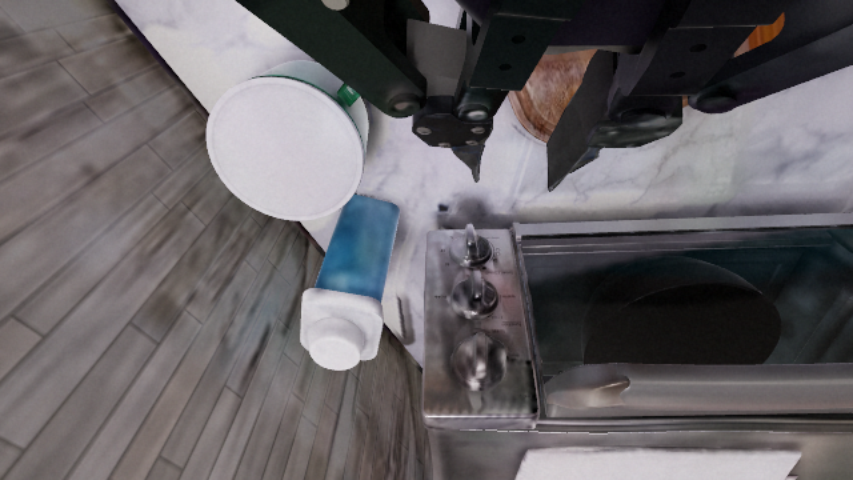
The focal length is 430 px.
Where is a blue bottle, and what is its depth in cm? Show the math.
Location: (340, 290)
Opposite edges: (320, 271), (386, 281)
Apparent size = √((386 − 320)² + (281 − 271)²) = 67 px
Actual size ≈ 5.2 cm
Depth = focal length × actual size ÷ apparent size = 430 × 5.2 ÷ 67 = 33.4 cm
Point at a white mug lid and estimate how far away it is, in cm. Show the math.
Location: (273, 134)
Opposite edges: (207, 149), (363, 149)
Apparent size = 363 − 207 = 156 px
Actual size ≈ 11.3 cm
Depth = focal length × actual size ÷ apparent size = 430 × 11.3 ÷ 156 = 31.1 cm
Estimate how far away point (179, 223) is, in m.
0.32
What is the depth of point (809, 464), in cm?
30.4
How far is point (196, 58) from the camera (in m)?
0.35
